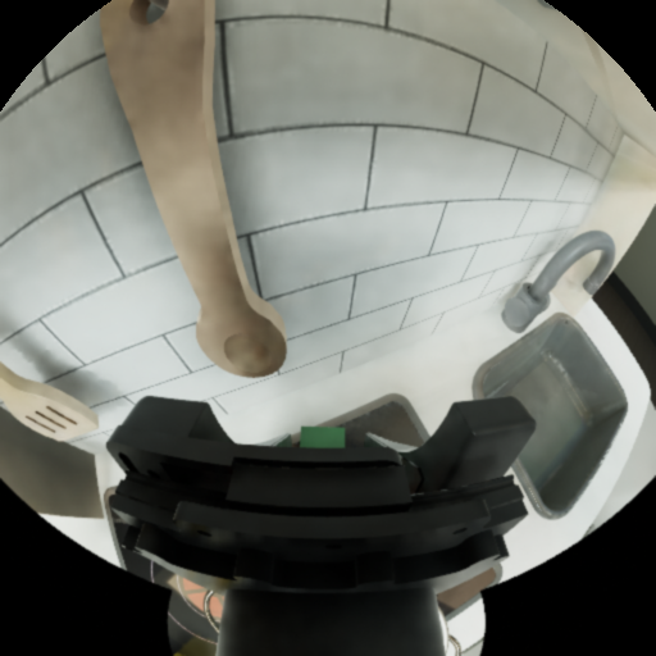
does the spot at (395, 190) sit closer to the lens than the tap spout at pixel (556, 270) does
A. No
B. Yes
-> B.
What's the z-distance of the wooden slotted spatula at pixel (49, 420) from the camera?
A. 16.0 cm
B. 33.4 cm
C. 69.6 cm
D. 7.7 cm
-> D.
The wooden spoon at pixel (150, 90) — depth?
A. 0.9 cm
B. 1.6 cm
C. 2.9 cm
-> C.
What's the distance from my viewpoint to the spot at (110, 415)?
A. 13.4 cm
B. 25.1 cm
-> A.
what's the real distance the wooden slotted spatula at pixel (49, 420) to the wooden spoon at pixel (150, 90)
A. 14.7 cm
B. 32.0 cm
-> A.
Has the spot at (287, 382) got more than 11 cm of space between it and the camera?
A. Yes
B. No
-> A.
